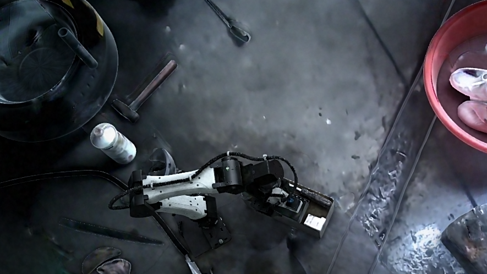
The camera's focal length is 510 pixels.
<question>The white spray can — depth?</question>
<answer>1.59 m</answer>
<question>Am I right that the white spray can is wider than 0.04 m?</question>
<answer>yes</answer>
<question>Compute the depth of the black hose located at (110, 177) in camera coordinates.</question>
<answer>1.73 m</answer>
